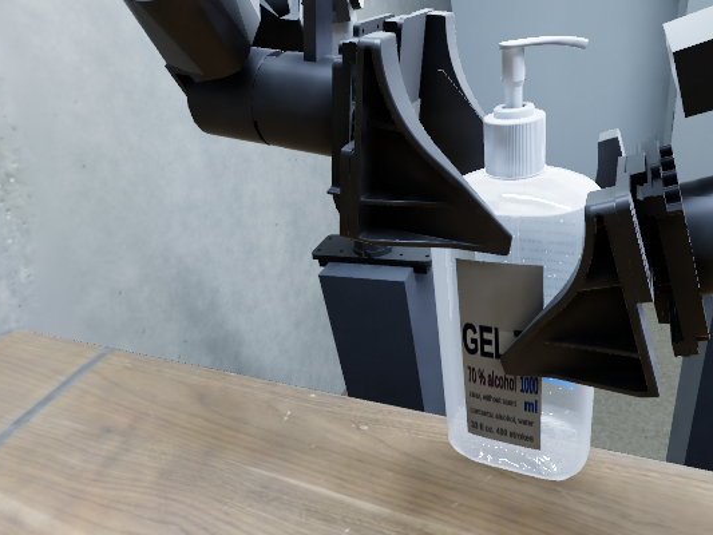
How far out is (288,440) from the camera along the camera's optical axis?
503 mm

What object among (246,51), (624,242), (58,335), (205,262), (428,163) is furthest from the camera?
(205,262)

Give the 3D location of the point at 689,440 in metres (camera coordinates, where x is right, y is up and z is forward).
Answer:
(0.428, -0.223, 0.669)

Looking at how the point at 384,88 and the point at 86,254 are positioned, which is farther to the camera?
the point at 86,254

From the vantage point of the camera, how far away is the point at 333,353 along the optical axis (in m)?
1.735

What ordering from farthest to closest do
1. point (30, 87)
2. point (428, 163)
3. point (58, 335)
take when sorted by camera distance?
point (58, 335) → point (30, 87) → point (428, 163)

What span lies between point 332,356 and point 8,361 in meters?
1.099

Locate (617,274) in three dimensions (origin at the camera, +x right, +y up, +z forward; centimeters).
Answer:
(11.5, -0.3, 22.9)

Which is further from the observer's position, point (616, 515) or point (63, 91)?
point (63, 91)

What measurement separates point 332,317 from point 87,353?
0.353 metres

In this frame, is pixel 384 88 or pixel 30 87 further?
pixel 30 87

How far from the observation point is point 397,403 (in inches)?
33.94

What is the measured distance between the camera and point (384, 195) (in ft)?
0.864

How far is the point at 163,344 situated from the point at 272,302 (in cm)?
38.1

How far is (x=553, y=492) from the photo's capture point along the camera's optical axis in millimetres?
408

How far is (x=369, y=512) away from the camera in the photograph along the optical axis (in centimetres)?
42.0

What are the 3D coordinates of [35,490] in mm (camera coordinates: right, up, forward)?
(-316, -219, 504)

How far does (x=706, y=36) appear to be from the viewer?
0.619ft

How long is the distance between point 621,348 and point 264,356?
1.221 m

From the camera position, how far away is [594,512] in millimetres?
388

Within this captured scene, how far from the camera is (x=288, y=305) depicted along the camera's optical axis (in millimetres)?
1480

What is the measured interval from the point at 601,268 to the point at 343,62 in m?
0.156

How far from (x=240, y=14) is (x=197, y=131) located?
93.2 centimetres
